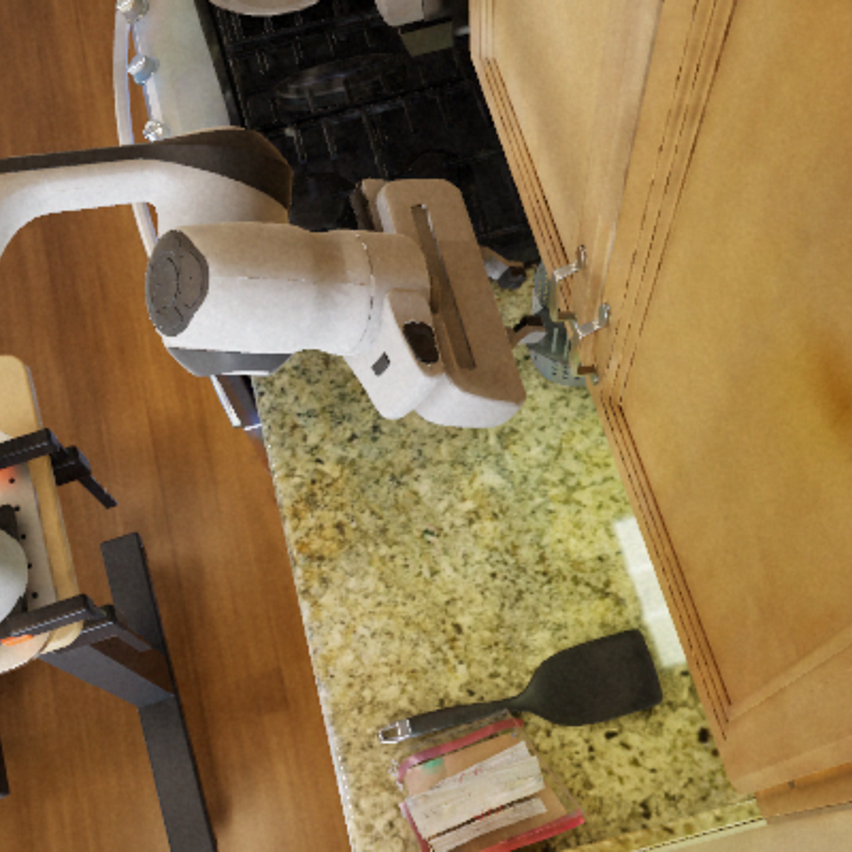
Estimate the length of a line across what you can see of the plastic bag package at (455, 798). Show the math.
Physical span ≈ 17.3 cm
Edge pixels: (400, 820), (547, 764)
Apparent span = √((547 - 400)² + (820 - 764)²) = 157 px
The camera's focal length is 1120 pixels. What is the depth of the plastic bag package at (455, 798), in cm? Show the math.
Depth = focal length × physical span / apparent span = 1120 × 17.3 / 157 = 123.4 cm
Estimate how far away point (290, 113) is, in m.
1.687
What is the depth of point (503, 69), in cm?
98.6
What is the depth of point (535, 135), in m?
0.928
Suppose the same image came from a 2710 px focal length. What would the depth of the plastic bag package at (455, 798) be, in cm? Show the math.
Depth = focal length × physical span / apparent span = 2710 × 17.3 / 157 = 298.6 cm
